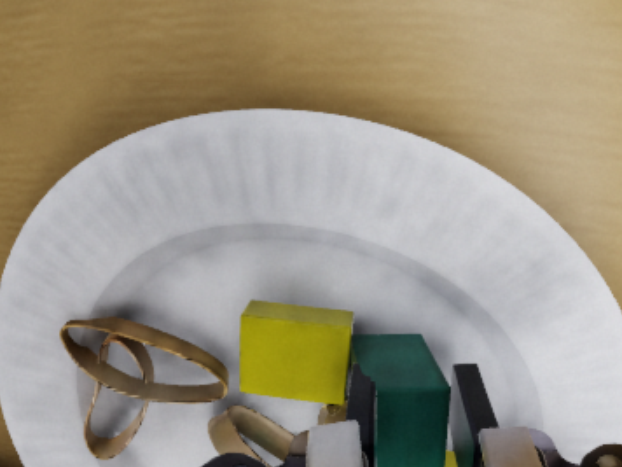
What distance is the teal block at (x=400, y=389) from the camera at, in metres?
~0.119 m
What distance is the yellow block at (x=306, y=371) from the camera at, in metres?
~0.143 m
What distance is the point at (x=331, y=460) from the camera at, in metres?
~0.080 m
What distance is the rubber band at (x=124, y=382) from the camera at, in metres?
~0.149 m
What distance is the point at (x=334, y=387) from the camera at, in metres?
~0.144 m
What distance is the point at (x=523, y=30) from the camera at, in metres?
~0.123 m
